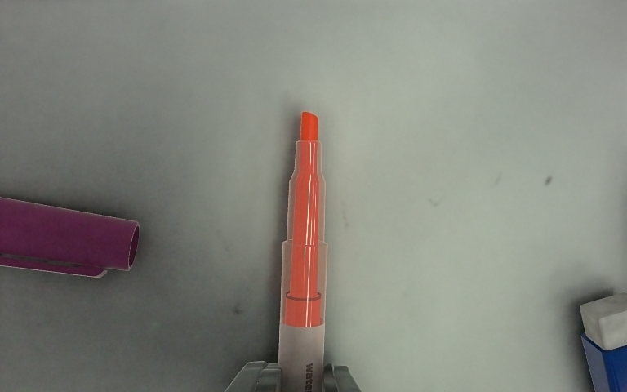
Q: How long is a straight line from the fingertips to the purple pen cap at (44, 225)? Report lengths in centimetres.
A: 6.0 cm
